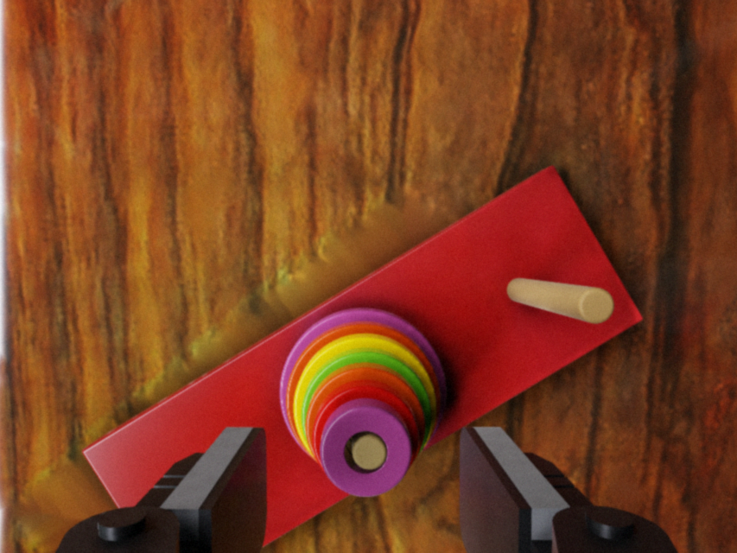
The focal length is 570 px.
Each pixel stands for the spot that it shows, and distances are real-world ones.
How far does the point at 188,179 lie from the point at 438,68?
0.093m

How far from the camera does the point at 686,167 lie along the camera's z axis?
196mm

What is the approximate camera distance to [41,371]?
195mm

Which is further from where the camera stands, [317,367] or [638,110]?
[638,110]

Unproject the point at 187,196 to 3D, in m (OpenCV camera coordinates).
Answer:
(-0.062, -0.027, 0.193)

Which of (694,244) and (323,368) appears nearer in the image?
(323,368)

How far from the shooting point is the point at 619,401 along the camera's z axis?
0.654 ft

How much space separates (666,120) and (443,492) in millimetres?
149

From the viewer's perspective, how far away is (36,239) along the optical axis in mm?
193

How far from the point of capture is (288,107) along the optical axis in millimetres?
193

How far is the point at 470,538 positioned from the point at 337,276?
110mm

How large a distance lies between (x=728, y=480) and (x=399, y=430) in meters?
0.147

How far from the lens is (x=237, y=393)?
18.4 centimetres

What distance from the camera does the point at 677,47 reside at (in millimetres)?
194

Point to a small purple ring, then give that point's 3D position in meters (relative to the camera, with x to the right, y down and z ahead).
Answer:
(333, 446), at (-0.008, 0.037, 0.125)

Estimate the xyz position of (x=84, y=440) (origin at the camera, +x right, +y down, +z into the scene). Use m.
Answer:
(-0.099, 0.057, 0.196)

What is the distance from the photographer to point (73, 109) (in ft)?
0.627
